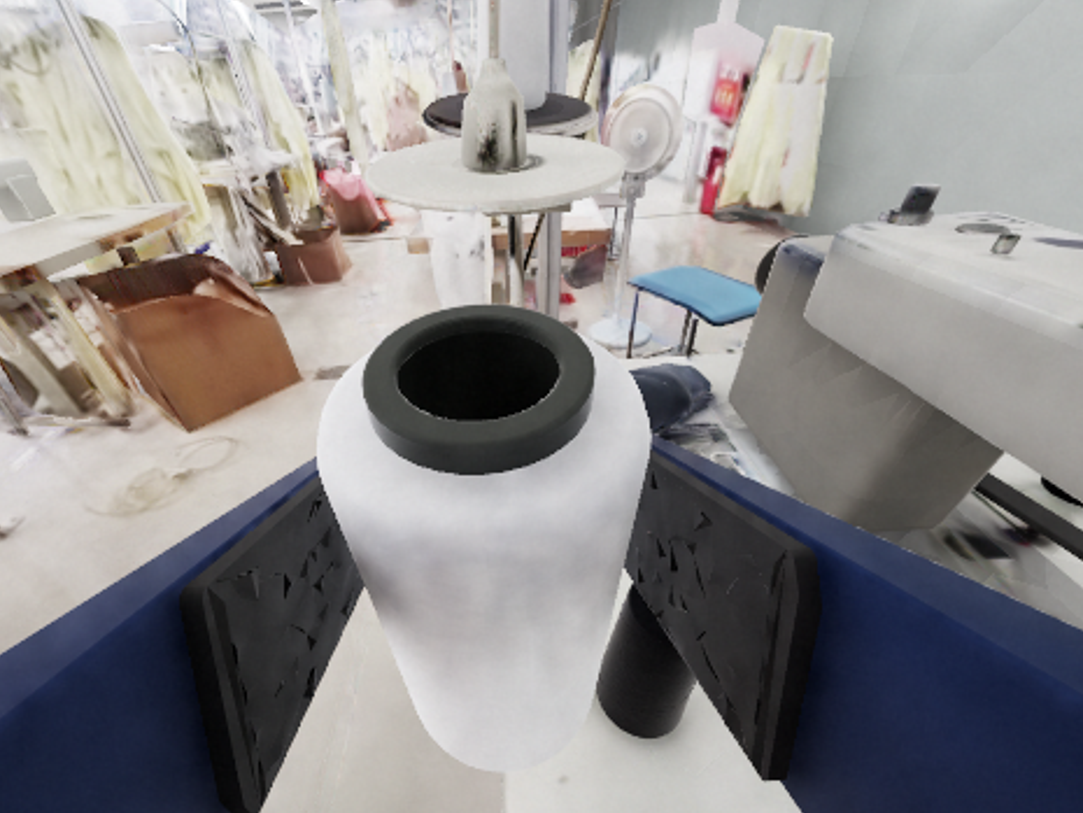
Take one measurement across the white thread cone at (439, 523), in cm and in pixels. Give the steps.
Actual span ~ 4.0 cm
Opposite edges: (328, 497), (624, 566)
Apparent span = sqrt((624 - 328)**2 + (566 - 497)**2) = 304 px
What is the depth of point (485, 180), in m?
0.20
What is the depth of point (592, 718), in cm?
27.8
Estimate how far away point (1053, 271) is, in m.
0.23
